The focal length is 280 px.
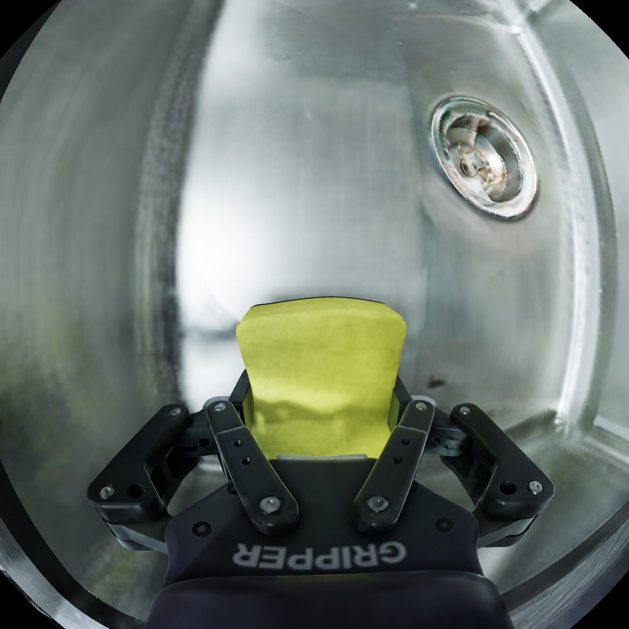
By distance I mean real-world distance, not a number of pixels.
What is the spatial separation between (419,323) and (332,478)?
5.14 inches

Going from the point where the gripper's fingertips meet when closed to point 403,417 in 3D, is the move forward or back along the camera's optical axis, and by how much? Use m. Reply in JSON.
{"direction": "back", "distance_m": 0.061}

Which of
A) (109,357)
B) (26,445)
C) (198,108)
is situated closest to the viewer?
(26,445)

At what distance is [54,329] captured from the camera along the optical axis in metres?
0.081

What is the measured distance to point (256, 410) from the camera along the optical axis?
126 mm

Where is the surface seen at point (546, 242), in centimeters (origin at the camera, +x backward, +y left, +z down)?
(-18.1, -20.4, -6.3)

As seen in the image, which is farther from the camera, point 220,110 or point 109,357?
point 220,110

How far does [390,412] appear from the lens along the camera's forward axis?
0.412 ft

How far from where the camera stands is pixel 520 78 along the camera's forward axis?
0.160m

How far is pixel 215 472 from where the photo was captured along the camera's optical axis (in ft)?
0.561

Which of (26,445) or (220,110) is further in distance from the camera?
(220,110)

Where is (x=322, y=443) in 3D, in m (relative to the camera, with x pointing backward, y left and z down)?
(-0.132, -0.004, 0.066)

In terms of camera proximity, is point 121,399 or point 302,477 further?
point 121,399

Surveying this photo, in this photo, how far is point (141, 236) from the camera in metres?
0.145

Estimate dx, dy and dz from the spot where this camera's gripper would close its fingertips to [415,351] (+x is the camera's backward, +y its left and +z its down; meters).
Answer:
(-0.021, -0.066, -0.012)

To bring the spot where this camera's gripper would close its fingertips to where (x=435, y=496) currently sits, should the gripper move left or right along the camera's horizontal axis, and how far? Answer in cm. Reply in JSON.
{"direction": "right", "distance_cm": 3.1}

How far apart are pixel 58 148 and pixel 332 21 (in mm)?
237

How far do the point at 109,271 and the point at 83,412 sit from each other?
74 millimetres

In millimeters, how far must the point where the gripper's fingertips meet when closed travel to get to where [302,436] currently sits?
37

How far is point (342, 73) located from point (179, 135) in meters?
0.129

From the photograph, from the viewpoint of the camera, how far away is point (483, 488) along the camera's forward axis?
0.250 feet

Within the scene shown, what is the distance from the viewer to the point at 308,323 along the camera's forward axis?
11.8 cm

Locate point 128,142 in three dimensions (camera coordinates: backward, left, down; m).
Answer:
(-0.116, 0.109, -0.100)

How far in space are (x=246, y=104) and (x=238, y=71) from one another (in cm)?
3.7

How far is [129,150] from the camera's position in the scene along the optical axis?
11.9cm

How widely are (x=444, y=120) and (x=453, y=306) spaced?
0.494 ft

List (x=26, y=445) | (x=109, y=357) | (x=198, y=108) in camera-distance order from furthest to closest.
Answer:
(x=198, y=108) > (x=109, y=357) > (x=26, y=445)
